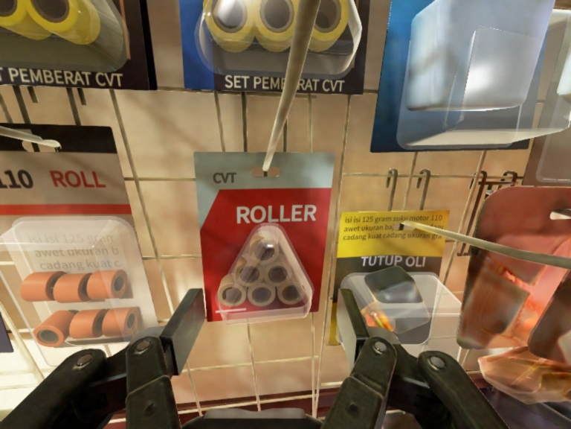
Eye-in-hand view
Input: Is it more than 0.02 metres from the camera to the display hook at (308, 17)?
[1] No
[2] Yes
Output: 2
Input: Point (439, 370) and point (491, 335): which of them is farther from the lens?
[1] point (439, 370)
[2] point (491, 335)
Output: 2
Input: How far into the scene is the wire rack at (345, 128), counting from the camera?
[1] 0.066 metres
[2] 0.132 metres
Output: 2
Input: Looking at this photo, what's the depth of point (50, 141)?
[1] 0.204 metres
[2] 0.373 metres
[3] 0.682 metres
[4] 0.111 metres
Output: 4
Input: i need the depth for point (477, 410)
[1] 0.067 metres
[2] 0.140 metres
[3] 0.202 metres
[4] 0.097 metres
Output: 1
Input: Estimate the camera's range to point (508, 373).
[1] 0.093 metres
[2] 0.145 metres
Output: 2
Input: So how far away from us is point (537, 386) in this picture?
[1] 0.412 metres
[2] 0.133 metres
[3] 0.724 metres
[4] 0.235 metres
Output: 2
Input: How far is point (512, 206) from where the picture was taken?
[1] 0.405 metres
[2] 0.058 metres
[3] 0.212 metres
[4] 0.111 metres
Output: 4
